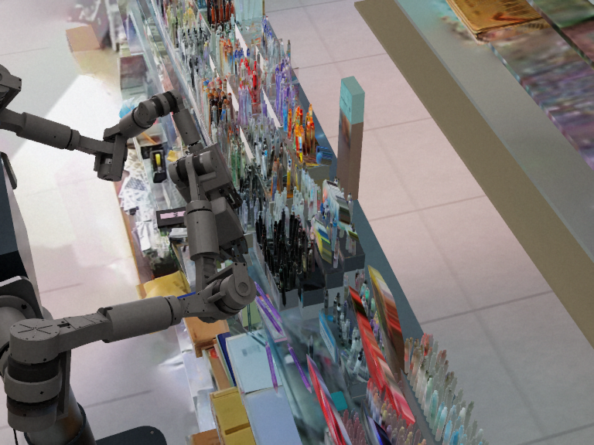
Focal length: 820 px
[request] Tell me how far into the scene point <66, 426> sits, measured from the camera. Roughly is fine. Reply in plain English.
[reply] Approximately 2.0 metres.
[request] How far does the camera sit from point <101, 335>? Roughly is fine. Reply in plain English.
[reply] Close to 1.3 metres.
[request] For this image, determine the depth of the black pen located at <275, 245>. Roughly is fine. Reply in plain English.
[reply] Its depth is about 2.0 metres.
